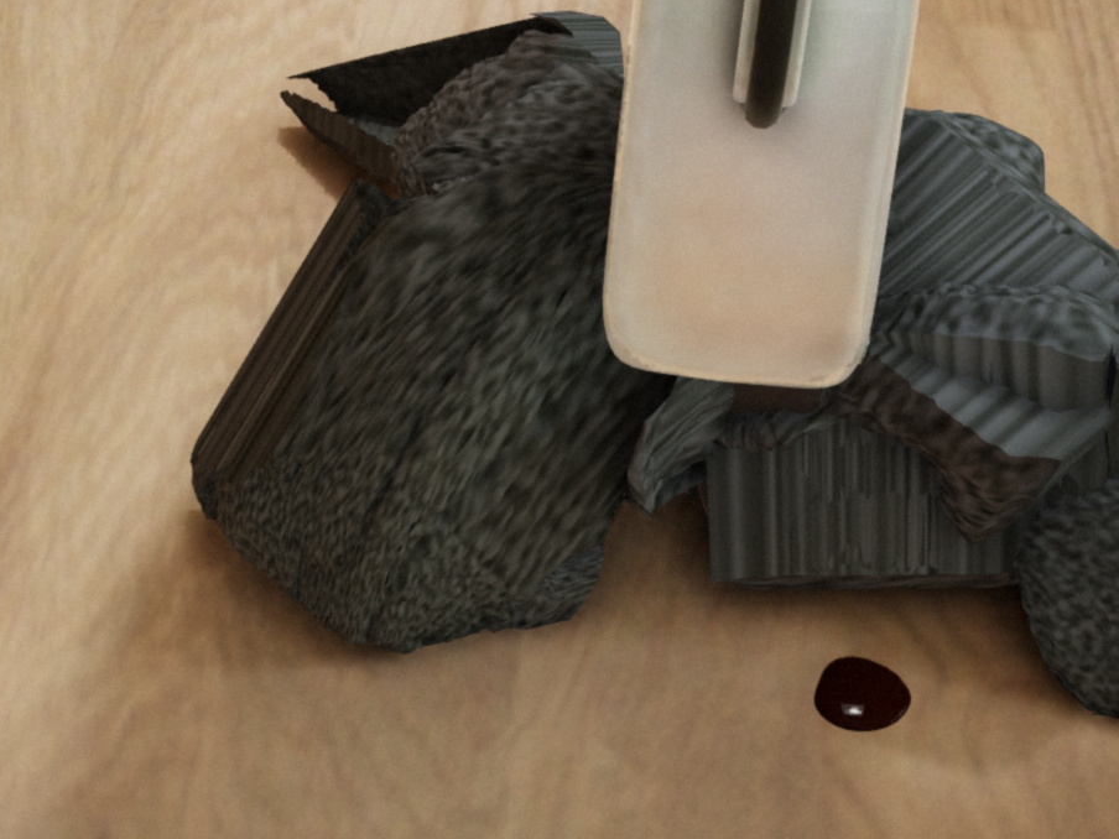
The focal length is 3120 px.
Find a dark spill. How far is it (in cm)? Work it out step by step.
Position in the image: (857, 703)
Opposite edges: (819, 678), (904, 714)
Apparent size = √((904 − 819)² + (714 − 678)²) = 92 px
Real size ≈ 1.5 cm
Depth = focal length × real size ÷ apparent size = 3120 × 1.5 ÷ 92 = 50.9 cm
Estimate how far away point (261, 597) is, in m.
0.532
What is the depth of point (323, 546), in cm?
50.5
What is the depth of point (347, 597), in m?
0.508
